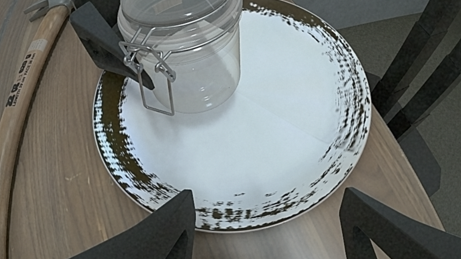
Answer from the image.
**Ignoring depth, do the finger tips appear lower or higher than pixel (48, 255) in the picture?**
In the picture, the finger tips appear higher than pixel (48, 255).

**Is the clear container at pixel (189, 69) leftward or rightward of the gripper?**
The answer is left.

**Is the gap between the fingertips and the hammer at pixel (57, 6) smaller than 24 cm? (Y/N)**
N.

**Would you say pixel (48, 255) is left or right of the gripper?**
Left.

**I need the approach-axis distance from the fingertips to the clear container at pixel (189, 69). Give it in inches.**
Around 3.1 in forward.

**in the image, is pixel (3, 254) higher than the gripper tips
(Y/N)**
N.

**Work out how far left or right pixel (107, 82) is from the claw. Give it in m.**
0.150 m left to line up with pixel (107, 82).

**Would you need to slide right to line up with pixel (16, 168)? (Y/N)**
N.

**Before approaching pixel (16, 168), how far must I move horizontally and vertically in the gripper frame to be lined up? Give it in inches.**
The gripper should go 10.1 in left and 2.7 in down.

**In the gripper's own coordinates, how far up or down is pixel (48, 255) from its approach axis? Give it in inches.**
The TCP, moving up or down in the end effector's frame to center on pixel (48, 255), needs to go 4.5 in down.

